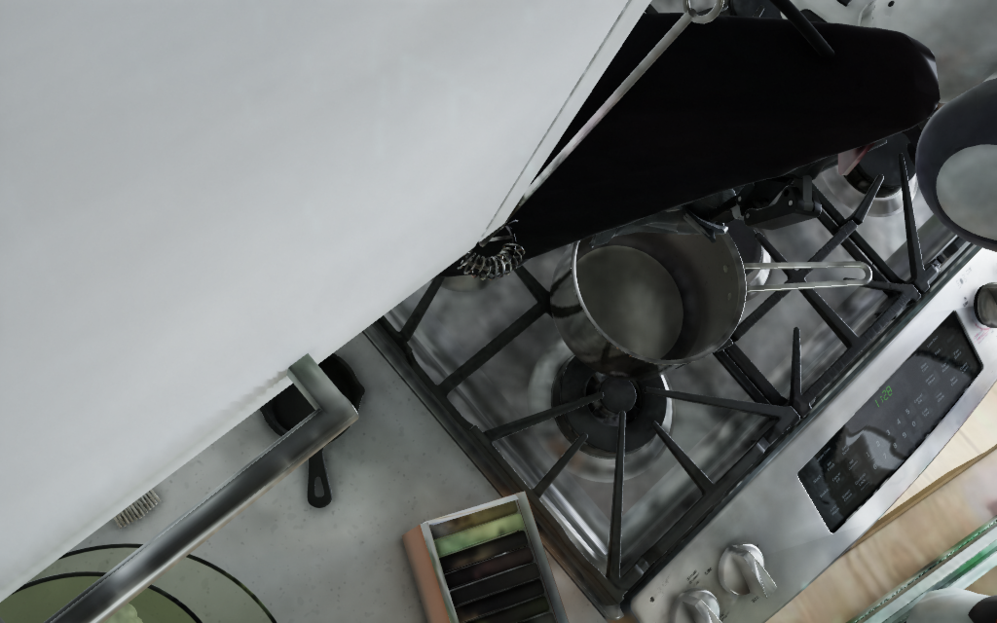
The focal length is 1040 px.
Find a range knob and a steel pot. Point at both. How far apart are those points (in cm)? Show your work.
Range knob: pixel (743, 573), depth ≈ 101.6 cm
Steel pot: pixel (644, 295), depth ≈ 105.4 cm
Difference in the image plane ≈ 28.8 cm
Depth difference = 105.4 - 101.6 = 3.8 cm
Distance = sqrt(difference in the image plane^2 + depth difference^2) = sqrt(28.8^2 + 3.8^2) = 29.0 cm
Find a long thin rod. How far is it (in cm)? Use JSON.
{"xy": [597, 117], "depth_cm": 46.2}
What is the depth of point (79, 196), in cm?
17.7
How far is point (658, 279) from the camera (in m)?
1.06
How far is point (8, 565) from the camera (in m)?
0.38
